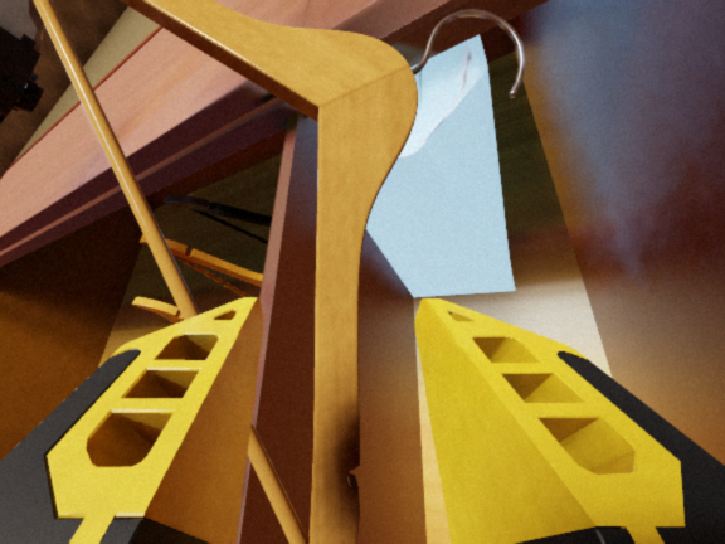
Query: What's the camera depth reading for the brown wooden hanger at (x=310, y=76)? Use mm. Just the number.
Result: 146
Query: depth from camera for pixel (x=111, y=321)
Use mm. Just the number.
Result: 1226
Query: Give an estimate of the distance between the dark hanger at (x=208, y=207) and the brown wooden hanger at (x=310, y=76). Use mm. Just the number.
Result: 451
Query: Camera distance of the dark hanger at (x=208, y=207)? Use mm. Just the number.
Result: 516
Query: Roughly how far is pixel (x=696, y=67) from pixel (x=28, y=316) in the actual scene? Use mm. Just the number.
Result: 1668
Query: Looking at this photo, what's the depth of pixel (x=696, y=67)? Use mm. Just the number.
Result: 227
